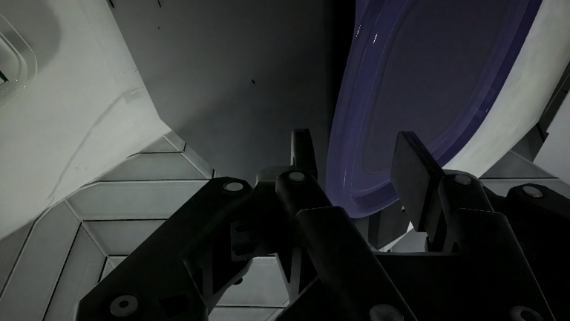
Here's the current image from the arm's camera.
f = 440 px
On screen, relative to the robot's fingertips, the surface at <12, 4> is higher.
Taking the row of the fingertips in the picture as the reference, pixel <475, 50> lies above it.
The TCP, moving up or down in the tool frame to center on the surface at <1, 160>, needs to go 14.2cm down.
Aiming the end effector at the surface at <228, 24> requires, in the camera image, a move up.
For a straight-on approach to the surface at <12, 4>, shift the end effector 26.1cm to the left and 1.8cm up.
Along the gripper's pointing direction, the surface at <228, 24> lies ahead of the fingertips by 11.6cm.
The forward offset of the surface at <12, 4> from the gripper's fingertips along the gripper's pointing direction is 27.4cm.
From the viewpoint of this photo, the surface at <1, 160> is 47.5cm away.
